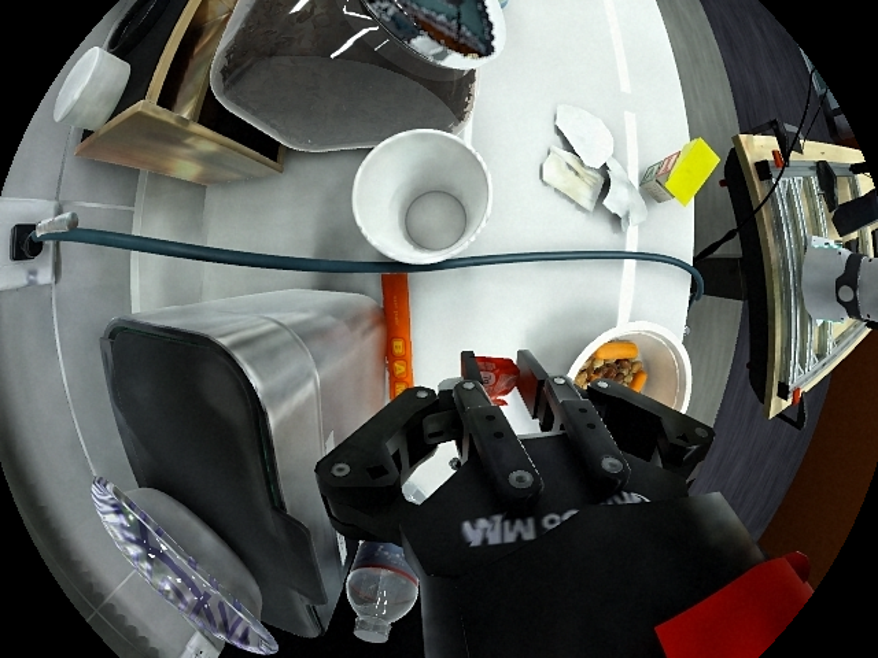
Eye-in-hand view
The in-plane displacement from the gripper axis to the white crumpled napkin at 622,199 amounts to 14.8 centimeters to the right and 11.3 centimeters up.
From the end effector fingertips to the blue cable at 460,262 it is 10.7 centimeters.
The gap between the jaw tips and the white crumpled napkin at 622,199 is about 21.9 centimeters.
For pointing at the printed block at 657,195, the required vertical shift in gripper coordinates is up.
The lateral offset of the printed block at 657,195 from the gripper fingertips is 20.4 centimeters to the right.
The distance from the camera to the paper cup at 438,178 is 24.8 centimeters.
